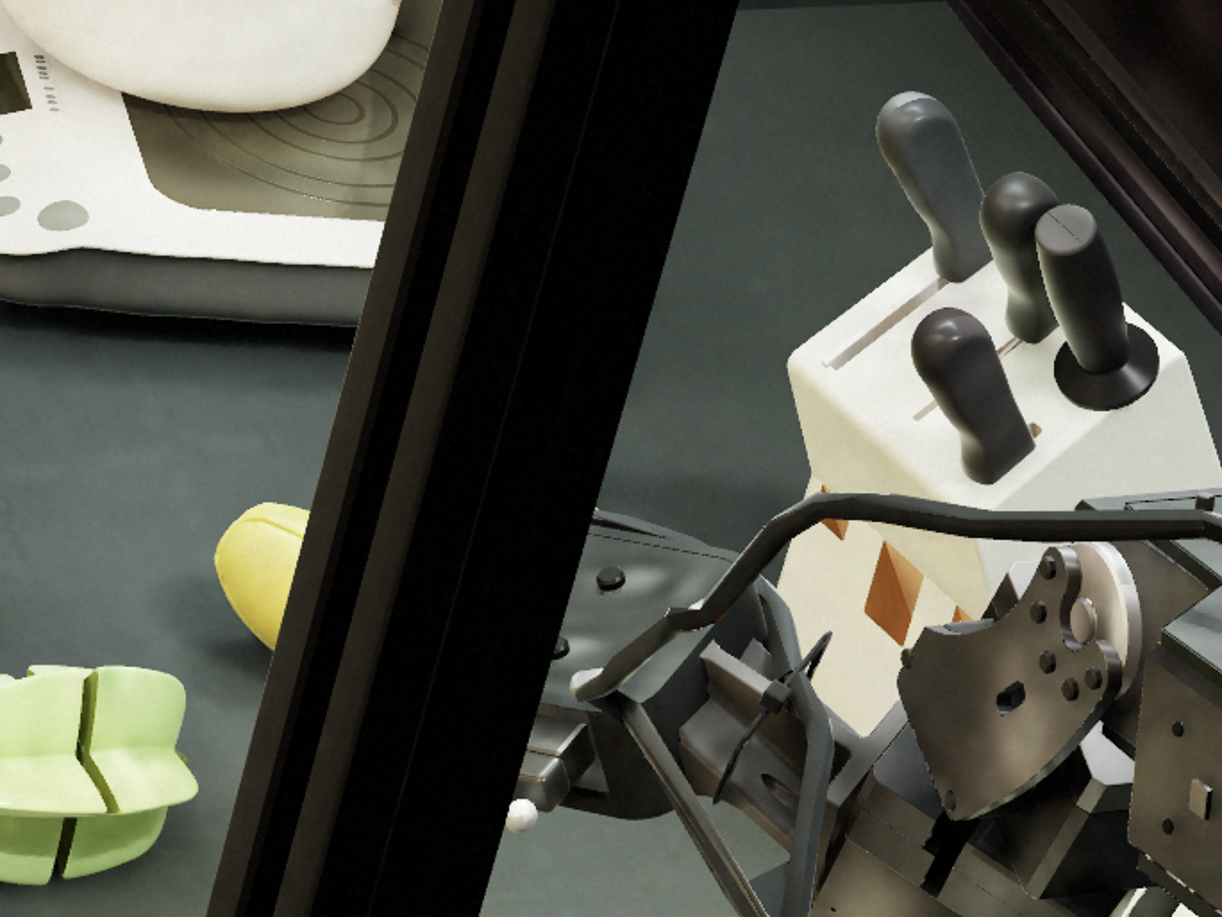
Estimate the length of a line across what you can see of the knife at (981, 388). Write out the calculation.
Actual size ≈ 1.7 cm
Edge pixels: (939, 409), (1006, 377)
Apparent size = √((1006 − 939)² + (409 − 377)²) = 74 px
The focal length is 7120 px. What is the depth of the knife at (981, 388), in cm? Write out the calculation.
Depth = focal length × actual size ÷ apparent size = 7120 × 1.7 ÷ 74 = 163.6 cm
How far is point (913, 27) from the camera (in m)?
2.015
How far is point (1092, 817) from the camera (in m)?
1.185
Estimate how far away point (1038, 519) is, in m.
1.107
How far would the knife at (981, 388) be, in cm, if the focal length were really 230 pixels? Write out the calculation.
Depth = focal length × actual size ÷ apparent size = 230 × 1.7 ÷ 74 = 5.3 cm
